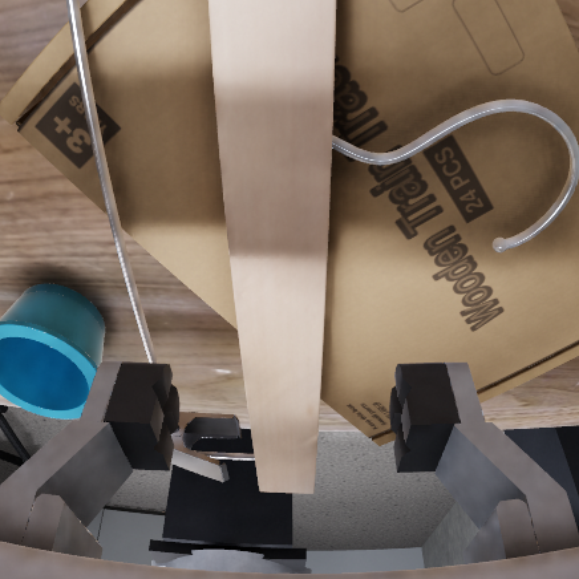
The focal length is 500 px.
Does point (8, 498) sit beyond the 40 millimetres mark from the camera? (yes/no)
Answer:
Yes
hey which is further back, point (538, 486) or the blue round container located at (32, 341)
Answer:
The blue round container located at (32, 341)
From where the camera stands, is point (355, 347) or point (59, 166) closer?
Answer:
Point (59, 166)
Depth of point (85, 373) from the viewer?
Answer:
233 millimetres
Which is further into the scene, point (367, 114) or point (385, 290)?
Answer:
Point (385, 290)
